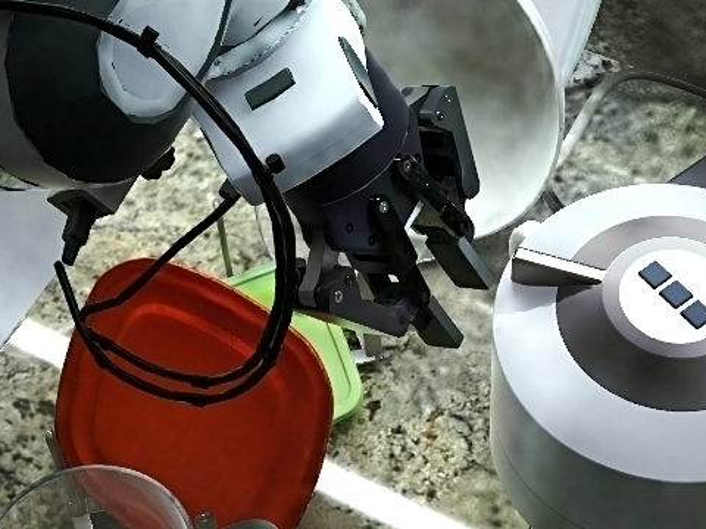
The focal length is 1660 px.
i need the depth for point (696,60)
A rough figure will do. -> 1.08 m
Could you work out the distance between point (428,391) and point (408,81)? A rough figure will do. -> 0.19 m
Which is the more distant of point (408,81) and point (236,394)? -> point (408,81)
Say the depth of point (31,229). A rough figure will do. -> 1.27 m
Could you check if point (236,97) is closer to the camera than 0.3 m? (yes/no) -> no
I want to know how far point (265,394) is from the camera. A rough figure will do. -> 0.88 m
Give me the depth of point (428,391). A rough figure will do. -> 0.99 m
